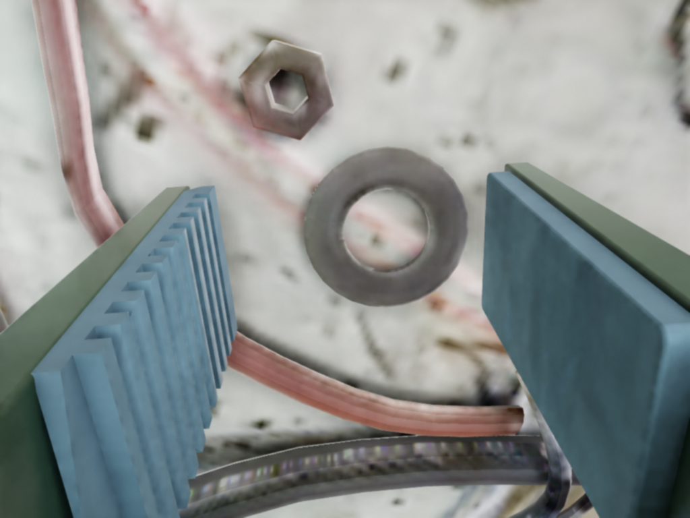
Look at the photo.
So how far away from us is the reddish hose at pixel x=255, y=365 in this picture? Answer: approx. 10.1 centimeters
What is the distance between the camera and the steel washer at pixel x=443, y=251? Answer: approx. 9.8 centimeters
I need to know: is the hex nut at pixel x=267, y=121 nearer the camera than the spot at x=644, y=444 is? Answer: no
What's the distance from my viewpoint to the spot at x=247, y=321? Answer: approx. 10.5 centimeters
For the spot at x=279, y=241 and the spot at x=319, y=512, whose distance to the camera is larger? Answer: the spot at x=319, y=512
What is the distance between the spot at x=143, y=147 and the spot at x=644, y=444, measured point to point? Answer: approx. 8.3 centimeters
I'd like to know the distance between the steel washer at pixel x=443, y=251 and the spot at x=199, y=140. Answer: approx. 4.7 centimeters
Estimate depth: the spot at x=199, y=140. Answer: approx. 9.2 centimeters
